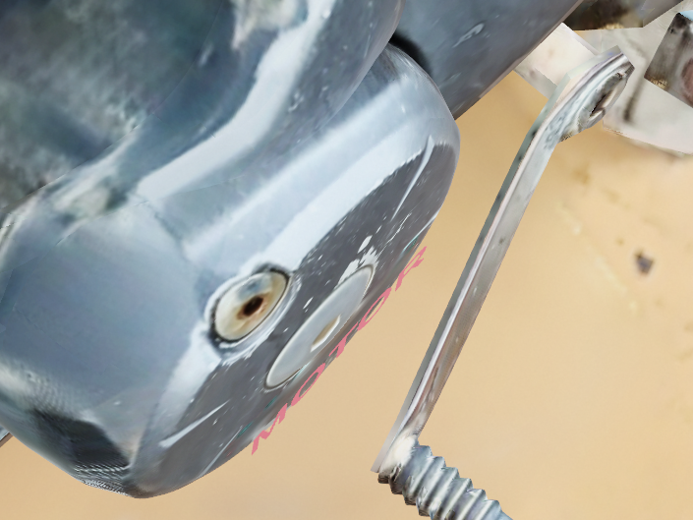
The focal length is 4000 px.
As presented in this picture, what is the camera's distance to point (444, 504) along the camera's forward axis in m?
1.129

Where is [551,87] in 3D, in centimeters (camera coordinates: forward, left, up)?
(115.2, -5.9, 5.0)

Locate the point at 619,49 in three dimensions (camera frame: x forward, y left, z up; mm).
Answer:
(1141, -78, 60)

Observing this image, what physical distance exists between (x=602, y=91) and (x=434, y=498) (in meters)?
0.126

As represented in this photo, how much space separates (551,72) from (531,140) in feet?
0.093

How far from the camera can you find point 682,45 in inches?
45.85

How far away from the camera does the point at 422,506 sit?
113.3 centimetres

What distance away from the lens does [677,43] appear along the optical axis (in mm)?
1165

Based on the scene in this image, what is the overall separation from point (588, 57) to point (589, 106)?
0.015 meters

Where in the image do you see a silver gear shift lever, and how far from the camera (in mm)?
(406, 466), 1134 mm

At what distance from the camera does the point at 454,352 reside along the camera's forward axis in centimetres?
115.1

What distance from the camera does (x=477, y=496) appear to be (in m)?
1.130

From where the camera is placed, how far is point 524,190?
1147 mm

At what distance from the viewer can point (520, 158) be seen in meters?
1.133

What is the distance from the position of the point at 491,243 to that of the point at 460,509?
0.253 feet
